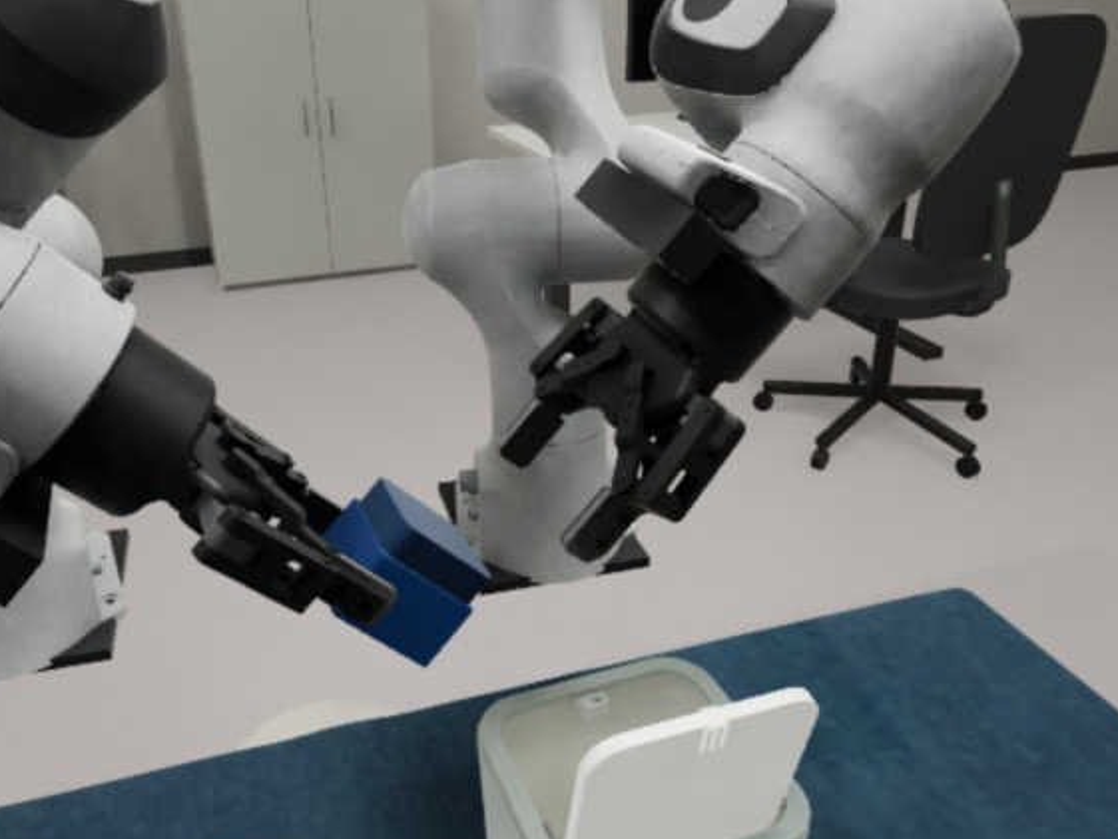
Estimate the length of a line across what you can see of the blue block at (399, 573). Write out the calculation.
Actual size ≈ 8.7 cm
Opposite edges: (329, 526), (466, 619)
Size in pixels = √((466 - 329)² + (619 - 526)²) = 166 px
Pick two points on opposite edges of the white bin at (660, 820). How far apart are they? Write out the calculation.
Actual size ≈ 16.8 cm
Opposite edges: (484, 806), (809, 806)
Size in pixels = 809 - 484 = 325 px
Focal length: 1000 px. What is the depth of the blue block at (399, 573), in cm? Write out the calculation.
Depth = focal length × actual size / size in pixels = 1000 × 8.7 / 166 = 52.4 cm
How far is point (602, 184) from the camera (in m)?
0.500
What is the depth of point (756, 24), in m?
0.493
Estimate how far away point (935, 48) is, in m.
0.454
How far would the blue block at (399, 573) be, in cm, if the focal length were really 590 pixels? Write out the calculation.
Depth = focal length × actual size / size in pixels = 590 × 8.7 / 166 = 30.9 cm
